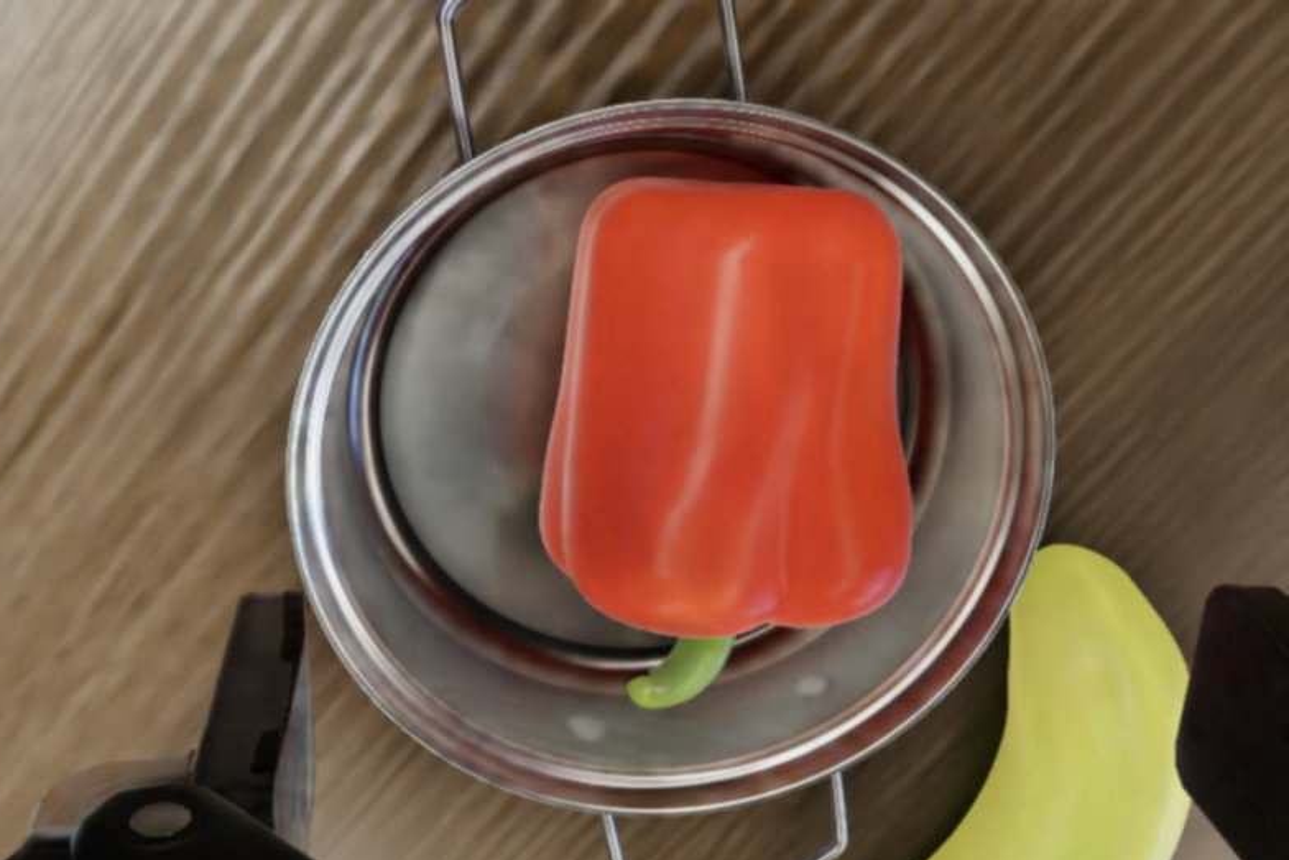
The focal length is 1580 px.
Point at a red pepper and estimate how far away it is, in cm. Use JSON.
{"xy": [770, 503], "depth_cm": 19.3}
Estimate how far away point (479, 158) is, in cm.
19.0
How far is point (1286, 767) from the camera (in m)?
0.138
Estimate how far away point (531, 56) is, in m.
0.216
